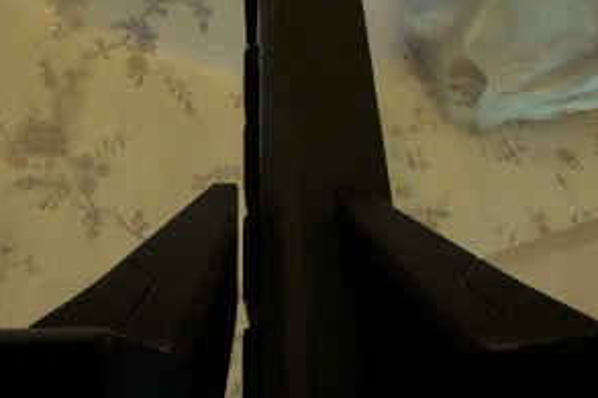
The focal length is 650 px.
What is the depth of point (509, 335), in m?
0.058
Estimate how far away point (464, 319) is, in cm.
6.1
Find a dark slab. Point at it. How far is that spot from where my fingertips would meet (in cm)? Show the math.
Where the fingertips would meet: at (273, 212), depth ≈ 11.1 cm
Dark slab: at (305, 396), depth ≈ 8.3 cm
Forward = object depth − fingertip depth = 8.3 − 11.1 = -2.8 cm
Right of the fingertips ≈ 0.3 cm
Down from the fingertips ≈ 2.1 cm
Straight-line distance = √(forward² + right² + down²) = √((-2.8)² + 0.3² + 2.1²) = 3.5 cm
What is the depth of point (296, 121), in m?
0.109
